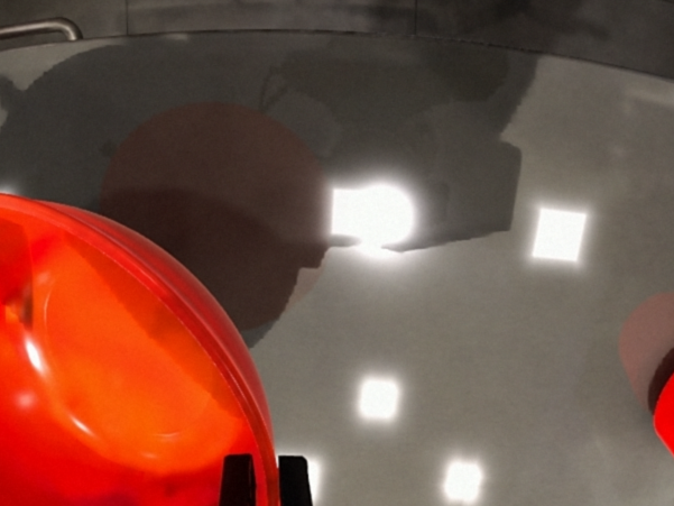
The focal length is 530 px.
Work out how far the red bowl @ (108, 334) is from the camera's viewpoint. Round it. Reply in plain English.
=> It's roughly 17 cm from the lens.
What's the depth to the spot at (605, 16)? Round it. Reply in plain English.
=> Maybe 95 cm.
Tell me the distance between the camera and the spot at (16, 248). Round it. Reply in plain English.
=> It's roughly 15 cm from the lens.
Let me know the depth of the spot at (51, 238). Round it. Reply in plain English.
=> Somewhere near 15 cm.
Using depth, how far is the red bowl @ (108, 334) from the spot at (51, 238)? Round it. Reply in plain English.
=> Straight line: 4 cm.
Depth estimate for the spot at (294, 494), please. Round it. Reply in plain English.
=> I'd say 11 cm.
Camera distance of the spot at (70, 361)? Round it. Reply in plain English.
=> Close to 18 cm.
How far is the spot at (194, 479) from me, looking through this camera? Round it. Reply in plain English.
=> The spot at (194, 479) sits about 17 cm away.
